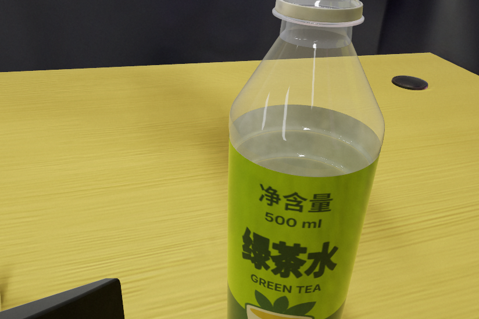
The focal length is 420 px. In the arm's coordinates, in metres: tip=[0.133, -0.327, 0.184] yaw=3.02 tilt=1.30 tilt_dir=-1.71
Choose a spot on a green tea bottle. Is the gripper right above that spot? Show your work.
Green tea bottle: pixel (314, 187)
Going straight down, the gripper lands: below the image
Gap right in the image ≈ 0.002 m
Gap up in the image ≈ 0.065 m
Image right, in the arm's axes = (cos(yaw), sin(yaw)) = (cos(3.02), sin(3.02)) = (-0.993, 0.121)
Image up, in the arm's axes = (-sin(yaw), cos(yaw)) = (-0.121, -0.993)
Move = gap right · image right + gap up · image up = 0.002 · (-0.993, 0.121) + 0.065 · (-0.121, -0.993) = (-0.010, -0.064) m
Target = tip + move = (0.133, -0.327) + (-0.010, -0.064) = (0.123, -0.391) m
Length of the move = √((-0.010)² + (-0.064)²) = 0.065 m
Lined up (within 0.02 m)? 0.065 ≥ 0.02, so no
